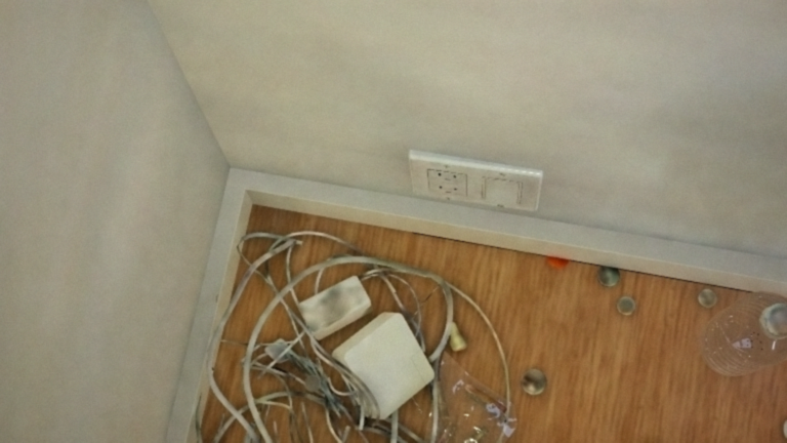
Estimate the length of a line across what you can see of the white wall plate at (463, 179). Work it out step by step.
Physical size: about 10.9 cm
Opposite edges: (411, 171), (539, 192)
Size in the image = sqrt((539 - 411)^2 + (192 - 171)^2) = 130 px
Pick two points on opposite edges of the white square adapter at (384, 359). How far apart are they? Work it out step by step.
Physical size: about 7.6 cm
Opposite edges: (361, 328), (412, 396)
Size in the image = sqrt((412 - 361)^2 + (396 - 328)^2) = 85 px
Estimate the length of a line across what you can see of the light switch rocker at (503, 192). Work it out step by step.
Physical size: about 2.7 cm
Opposite edges: (485, 190), (517, 195)
Size in the image = sqrt((517 - 485)^2 + (195 - 190)^2) = 32 px
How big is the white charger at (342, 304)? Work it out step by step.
Physical size: about 6.0 cm
Opposite edges: (306, 322), (365, 293)
Size in the image = sqrt((365 - 306)^2 + (322 - 293)^2) = 66 px
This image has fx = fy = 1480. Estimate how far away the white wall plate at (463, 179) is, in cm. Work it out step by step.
Depth = focal length * physical size / size in the image = 1480 * 10.9 / 130 = 124.1 cm
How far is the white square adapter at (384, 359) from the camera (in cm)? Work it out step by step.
Depth = focal length * physical size / size in the image = 1480 * 7.6 / 85 = 132.3 cm
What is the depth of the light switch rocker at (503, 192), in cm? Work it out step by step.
Depth = focal length * physical size / size in the image = 1480 * 2.7 / 32 = 124.9 cm
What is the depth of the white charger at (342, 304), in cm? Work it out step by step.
Depth = focal length * physical size / size in the image = 1480 * 6.0 / 66 = 134.5 cm
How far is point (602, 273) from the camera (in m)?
1.378
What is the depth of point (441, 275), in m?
1.385
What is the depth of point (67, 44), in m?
0.839
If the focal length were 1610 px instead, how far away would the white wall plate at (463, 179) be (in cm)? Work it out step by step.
Depth = focal length * physical size / size in the image = 1610 * 10.9 / 130 = 135.0 cm
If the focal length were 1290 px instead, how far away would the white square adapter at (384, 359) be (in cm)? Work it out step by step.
Depth = focal length * physical size / size in the image = 1290 * 7.6 / 85 = 115.3 cm
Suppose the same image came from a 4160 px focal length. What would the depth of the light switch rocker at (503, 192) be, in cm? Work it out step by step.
Depth = focal length * physical size / size in the image = 4160 * 2.7 / 32 = 351.0 cm
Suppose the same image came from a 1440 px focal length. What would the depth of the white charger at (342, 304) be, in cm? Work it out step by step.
Depth = focal length * physical size / size in the image = 1440 * 6.0 / 66 = 130.9 cm
